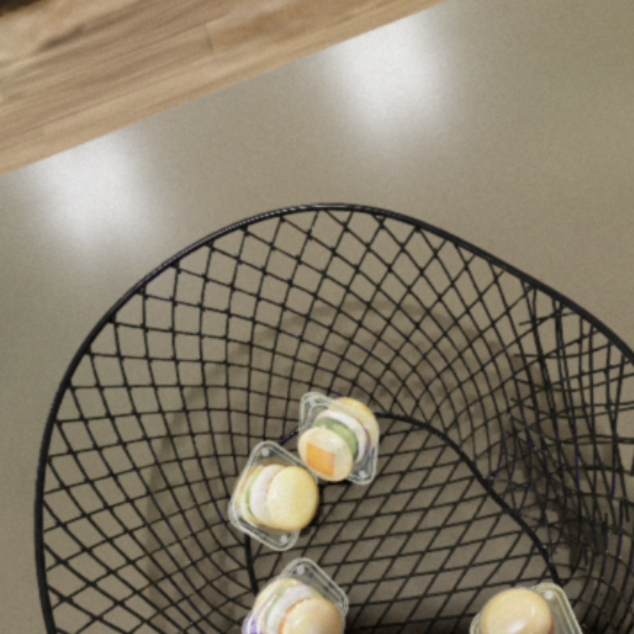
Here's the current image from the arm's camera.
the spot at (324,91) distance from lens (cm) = 47.8
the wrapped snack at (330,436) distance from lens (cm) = 31.5
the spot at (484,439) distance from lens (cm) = 33.6
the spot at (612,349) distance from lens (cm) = 34.4
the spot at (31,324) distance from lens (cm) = 43.4
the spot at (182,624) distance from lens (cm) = 32.5
